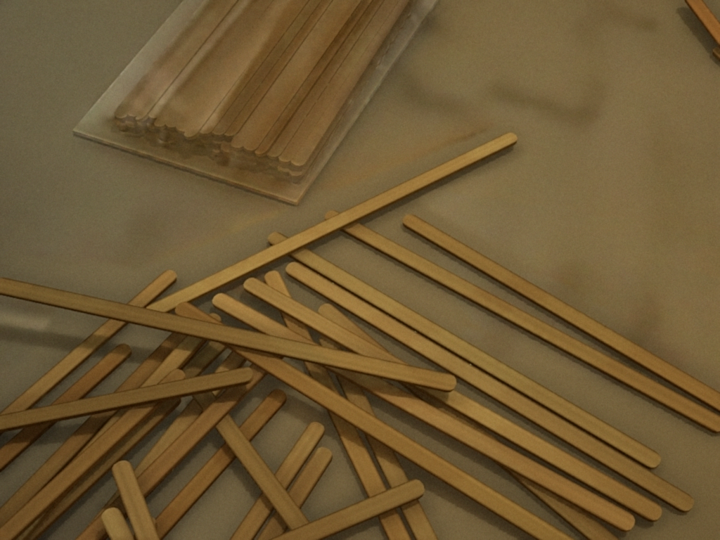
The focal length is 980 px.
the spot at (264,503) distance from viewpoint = 0.255m
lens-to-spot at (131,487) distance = 0.241m
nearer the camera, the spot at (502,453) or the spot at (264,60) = the spot at (502,453)
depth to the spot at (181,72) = 0.341m
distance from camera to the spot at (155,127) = 0.330m
